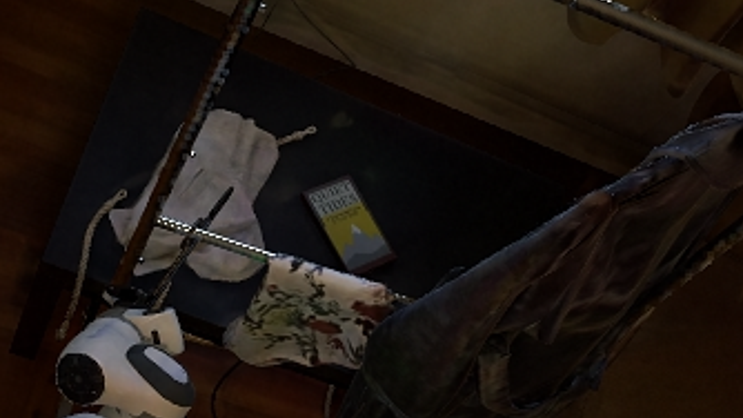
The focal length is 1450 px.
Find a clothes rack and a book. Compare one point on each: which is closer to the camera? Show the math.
Clothes rack: pixel (666, 36), depth ≈ 155.1 cm
Book: pixel (341, 227), depth ≈ 266.4 cm
Depths: 155.1 < 266.4
Closer: clothes rack
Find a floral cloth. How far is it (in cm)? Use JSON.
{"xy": [292, 307], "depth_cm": 224.6}
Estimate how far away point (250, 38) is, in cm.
328.8
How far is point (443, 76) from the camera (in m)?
3.345
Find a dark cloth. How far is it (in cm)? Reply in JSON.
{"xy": [450, 407], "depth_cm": 219.6}
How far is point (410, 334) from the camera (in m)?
1.948
